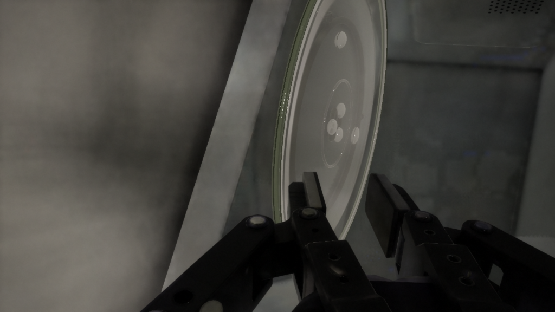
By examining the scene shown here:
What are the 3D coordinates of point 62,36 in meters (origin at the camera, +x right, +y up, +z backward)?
(-0.081, 0.045, -0.131)

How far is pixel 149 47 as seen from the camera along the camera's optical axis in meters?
0.17

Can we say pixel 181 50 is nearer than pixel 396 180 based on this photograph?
Yes

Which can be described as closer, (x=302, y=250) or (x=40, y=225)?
(x=302, y=250)

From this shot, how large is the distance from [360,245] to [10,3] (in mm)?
388

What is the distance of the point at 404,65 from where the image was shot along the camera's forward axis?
449 millimetres

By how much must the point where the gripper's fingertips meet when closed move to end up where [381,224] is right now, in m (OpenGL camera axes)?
(0.013, -0.011, 0.024)

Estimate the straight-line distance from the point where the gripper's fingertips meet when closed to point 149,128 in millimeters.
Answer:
101

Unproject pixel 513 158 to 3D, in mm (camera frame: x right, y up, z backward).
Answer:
(256, -3, -376)

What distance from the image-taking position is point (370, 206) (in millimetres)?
162

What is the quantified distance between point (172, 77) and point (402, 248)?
0.458 ft

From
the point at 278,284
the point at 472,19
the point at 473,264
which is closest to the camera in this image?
the point at 473,264

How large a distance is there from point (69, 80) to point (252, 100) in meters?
0.09

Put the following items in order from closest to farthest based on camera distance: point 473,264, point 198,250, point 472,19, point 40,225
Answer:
point 473,264 < point 40,225 < point 198,250 < point 472,19

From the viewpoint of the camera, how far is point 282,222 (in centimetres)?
12.7

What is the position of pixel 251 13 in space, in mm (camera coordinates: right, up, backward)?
(-16, 88, -213)

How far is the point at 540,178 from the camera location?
1.006 feet

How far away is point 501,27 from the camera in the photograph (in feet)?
1.09

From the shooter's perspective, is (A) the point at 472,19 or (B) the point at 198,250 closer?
(B) the point at 198,250

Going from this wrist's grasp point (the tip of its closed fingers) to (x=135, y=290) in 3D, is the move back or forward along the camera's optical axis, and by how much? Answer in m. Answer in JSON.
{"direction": "forward", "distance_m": 0.020}

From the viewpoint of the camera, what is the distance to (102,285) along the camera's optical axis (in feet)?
0.55

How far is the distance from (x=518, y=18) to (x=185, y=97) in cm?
31.0

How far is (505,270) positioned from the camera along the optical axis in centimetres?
10.6

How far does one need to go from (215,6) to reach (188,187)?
0.11 m

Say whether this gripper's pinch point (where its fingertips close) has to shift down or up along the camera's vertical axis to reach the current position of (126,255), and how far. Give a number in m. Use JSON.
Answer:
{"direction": "down", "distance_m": 0.034}

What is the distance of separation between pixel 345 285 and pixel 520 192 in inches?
14.59

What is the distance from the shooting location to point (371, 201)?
161mm
